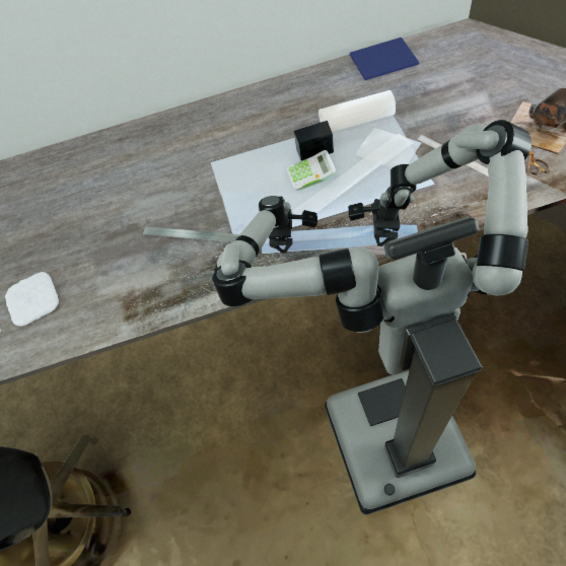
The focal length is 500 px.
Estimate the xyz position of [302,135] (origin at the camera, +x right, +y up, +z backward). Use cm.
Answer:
(6.6, 49.2, -168.1)

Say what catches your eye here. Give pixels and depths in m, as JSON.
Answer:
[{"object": "dark blue notebook", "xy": [384, 59], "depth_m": 1.945}, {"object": "black block", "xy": [323, 139], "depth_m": 1.679}, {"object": "rusty dark brown cylinder", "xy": [556, 107], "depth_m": 1.582}, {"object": "white roll", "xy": [369, 104], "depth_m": 1.736}]

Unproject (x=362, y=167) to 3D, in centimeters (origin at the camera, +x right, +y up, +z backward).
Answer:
(26.8, 38.7, -168.7)

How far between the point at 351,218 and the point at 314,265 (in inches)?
17.27

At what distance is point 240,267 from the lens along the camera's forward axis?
105.7 centimetres

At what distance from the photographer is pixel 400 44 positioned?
198.0cm

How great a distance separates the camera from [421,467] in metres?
1.84

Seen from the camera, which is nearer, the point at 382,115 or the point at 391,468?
the point at 382,115

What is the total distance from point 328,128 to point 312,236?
416mm

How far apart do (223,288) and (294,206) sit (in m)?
0.69

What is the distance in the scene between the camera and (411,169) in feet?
3.92

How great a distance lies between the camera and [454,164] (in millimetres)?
1106

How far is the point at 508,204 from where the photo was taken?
94.9 cm

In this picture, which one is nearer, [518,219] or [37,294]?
[518,219]

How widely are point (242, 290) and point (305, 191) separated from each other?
73.1 centimetres

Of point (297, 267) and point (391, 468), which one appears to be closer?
point (297, 267)

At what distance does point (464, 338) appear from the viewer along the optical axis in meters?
1.08

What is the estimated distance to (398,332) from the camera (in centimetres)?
113.7
